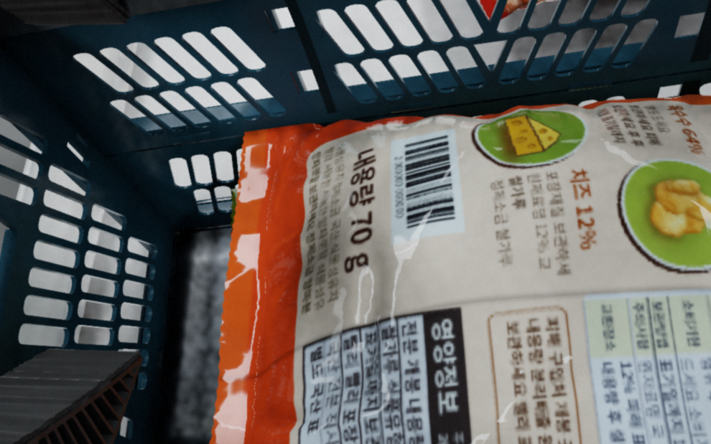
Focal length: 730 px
[request] Quick one: depth of the dark blue crate at (185, 336)? Give it in cm.
[reply] approximately 30.3 centimetres
[request] Please determine how far apart the spot at (665, 280) and the dark blue crate at (185, 336) are. Give it in cm.
[reply] approximately 19.7 centimetres
[request] does the camera sit more than 40 centimetres from the spot at (345, 194)
[reply] nope
[request] Need the closer of the spot at (674, 351) and the spot at (360, 237) to the camera.
[reply] the spot at (674, 351)
